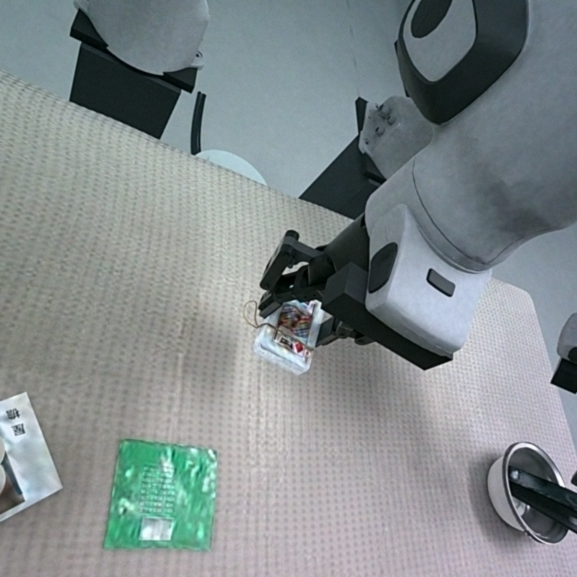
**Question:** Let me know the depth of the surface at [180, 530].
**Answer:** 40.8 cm.

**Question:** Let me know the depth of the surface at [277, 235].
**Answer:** 63.5 cm.

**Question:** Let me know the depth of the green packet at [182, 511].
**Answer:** 41.4 cm.

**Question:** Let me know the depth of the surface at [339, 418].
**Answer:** 55.9 cm.

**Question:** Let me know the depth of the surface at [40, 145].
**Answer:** 49.9 cm.

